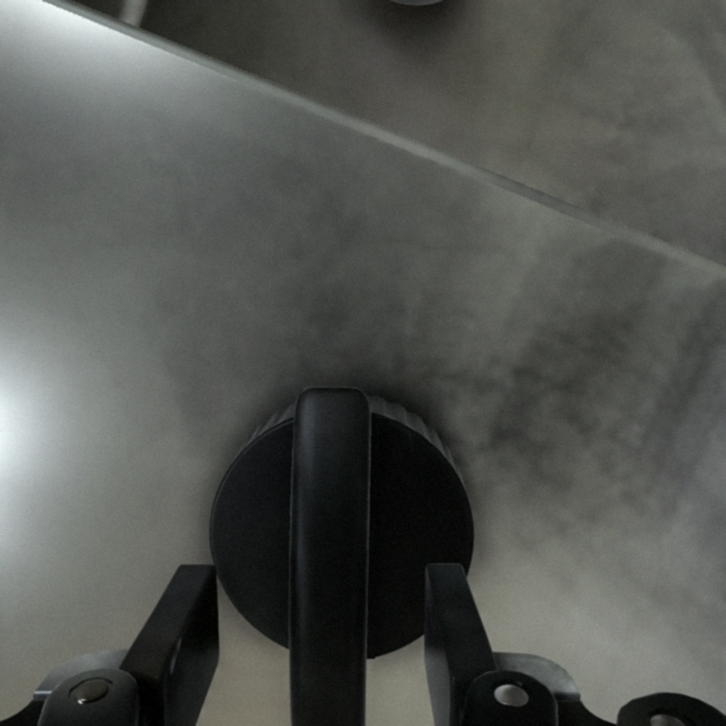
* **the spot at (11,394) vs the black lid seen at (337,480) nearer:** The black lid seen at (337,480)
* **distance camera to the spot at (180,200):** 18.0 centimetres
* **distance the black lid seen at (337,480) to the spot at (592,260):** 9.9 centimetres
